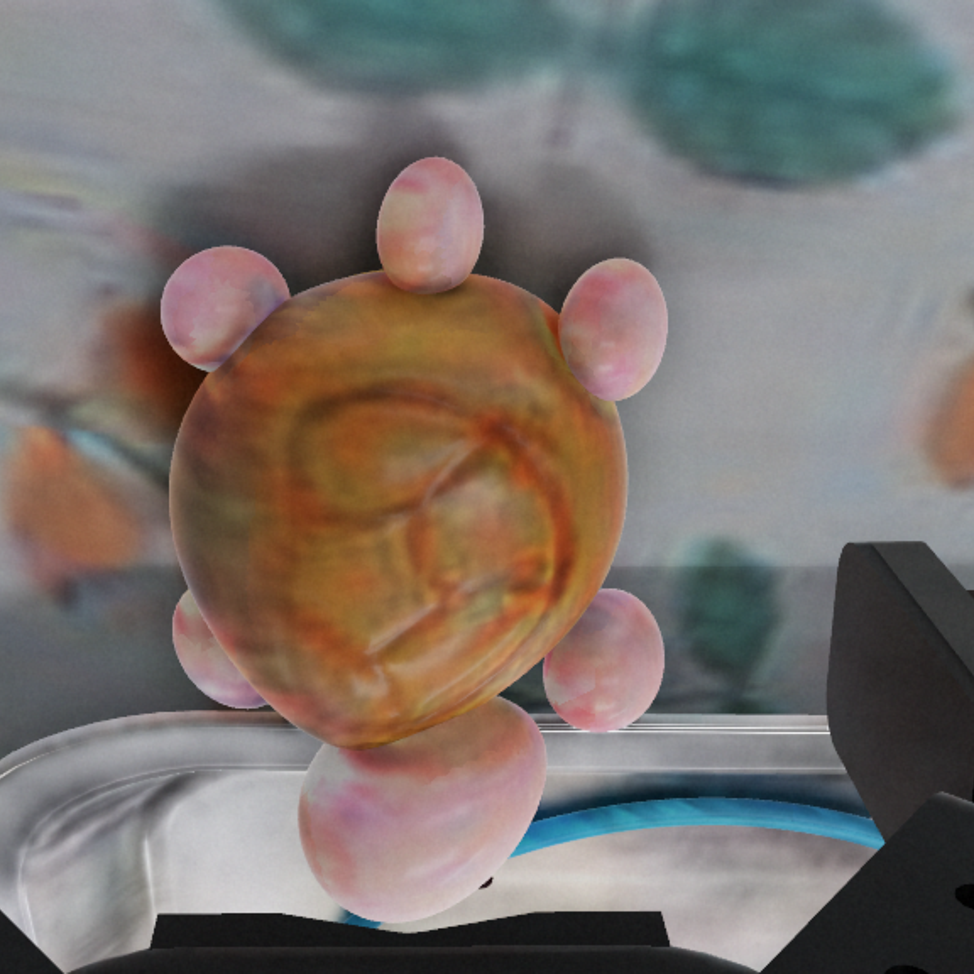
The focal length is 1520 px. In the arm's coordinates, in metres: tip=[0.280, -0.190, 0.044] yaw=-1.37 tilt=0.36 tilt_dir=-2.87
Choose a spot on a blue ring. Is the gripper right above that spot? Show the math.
Blue ring: at (629, 817)
Spot straight below the gripper: (395, 487)
Error right in the picture ≈ 0.034 m
Error up in the picture ≈ -0.072 m
Picture right, in the arm's axes = (cos(yaw), sin(yaw)) = (cos(-1.37), sin(-1.37)) = (0.199, -0.980)
Picture up, in the arm's axes = (-sin(yaw), cos(yaw)) = (0.980, 0.199)
Move = error right × picture right + error up × picture up = 0.034 × (0.199, -0.980) + (-0.072) × (0.980, 0.199) = (-0.064, -0.048) m
Goal = tip + move = (0.280, -0.190) + (-0.064, -0.048) = (0.216, -0.238) m
Distance to move = √((-0.064)² + (-0.048)²) = 0.080 m
Lined up (within 0.02 m)? 0.080 ≥ 0.02, so no
